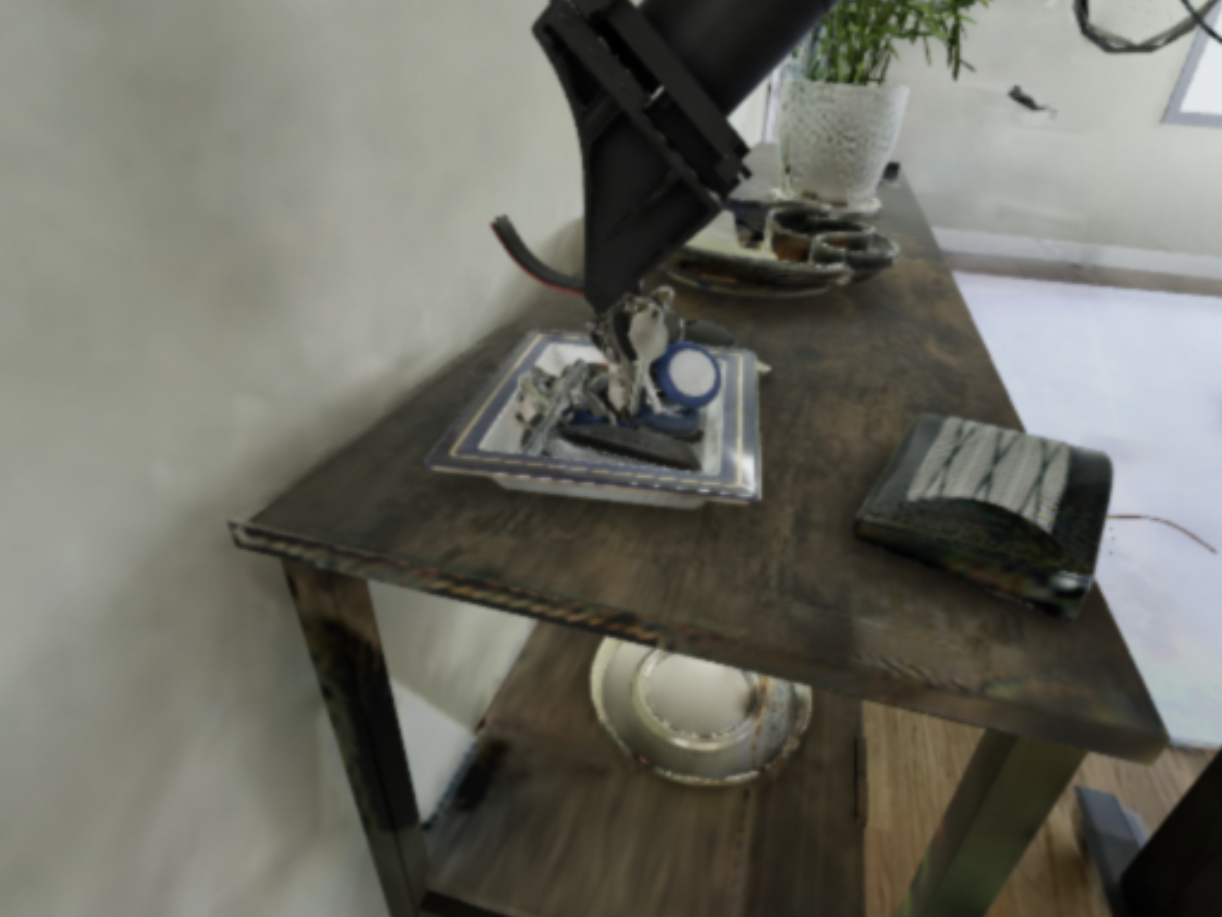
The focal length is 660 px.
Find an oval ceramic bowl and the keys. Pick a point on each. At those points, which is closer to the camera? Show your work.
Oval ceramic bowl: at (800, 244), depth ~ 60.1 cm
Keys: at (683, 376), depth ~ 34.5 cm
Comparison: 34.5 < 60.1
Closer: keys
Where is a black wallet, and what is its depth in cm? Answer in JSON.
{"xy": [1032, 548], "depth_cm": 25.6}
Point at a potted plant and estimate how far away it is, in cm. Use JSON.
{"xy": [836, 161], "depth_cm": 87.8}
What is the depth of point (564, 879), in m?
0.474
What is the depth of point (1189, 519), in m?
1.669
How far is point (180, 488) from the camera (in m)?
0.252
